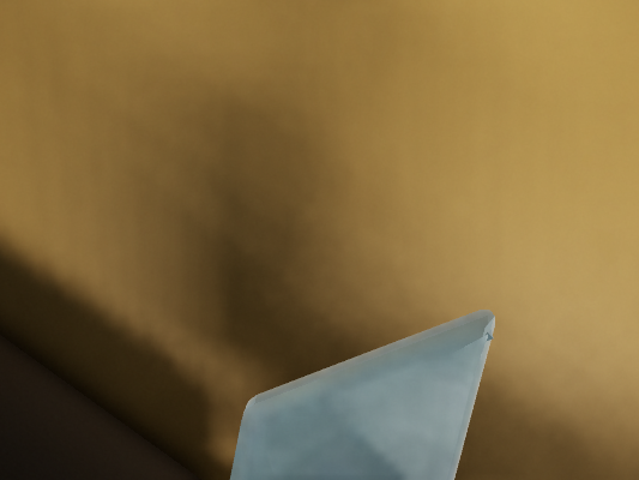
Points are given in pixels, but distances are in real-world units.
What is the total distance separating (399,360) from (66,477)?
0.098m

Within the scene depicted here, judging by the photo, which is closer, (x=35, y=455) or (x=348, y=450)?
(x=348, y=450)

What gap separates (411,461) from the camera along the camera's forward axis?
3.84 inches

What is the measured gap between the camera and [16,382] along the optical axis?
0.579 ft

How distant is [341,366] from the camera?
100mm

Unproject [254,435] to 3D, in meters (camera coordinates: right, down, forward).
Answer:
(-0.009, 0.026, 0.097)

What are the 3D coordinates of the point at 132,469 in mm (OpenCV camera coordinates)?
(-46, 57, 179)

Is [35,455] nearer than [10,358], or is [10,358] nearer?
[35,455]

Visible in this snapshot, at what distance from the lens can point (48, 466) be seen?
15.8 cm

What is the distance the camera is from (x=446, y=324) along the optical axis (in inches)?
3.93

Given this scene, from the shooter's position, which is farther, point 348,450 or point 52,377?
point 52,377

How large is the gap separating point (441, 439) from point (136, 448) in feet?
0.376

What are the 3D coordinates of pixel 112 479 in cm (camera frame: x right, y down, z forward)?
(-4.9, 5.6, 17.0)

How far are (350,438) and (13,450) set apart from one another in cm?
9.2

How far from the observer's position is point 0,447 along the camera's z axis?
15.3 centimetres

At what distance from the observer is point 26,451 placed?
0.516 ft

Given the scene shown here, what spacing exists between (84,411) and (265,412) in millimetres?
105

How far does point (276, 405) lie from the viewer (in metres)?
0.098

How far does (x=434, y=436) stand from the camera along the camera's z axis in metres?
0.097

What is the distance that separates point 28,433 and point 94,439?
1.9 cm

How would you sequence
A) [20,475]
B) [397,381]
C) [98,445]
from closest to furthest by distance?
[397,381] < [20,475] < [98,445]

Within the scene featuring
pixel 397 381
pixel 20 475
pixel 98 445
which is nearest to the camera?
pixel 397 381
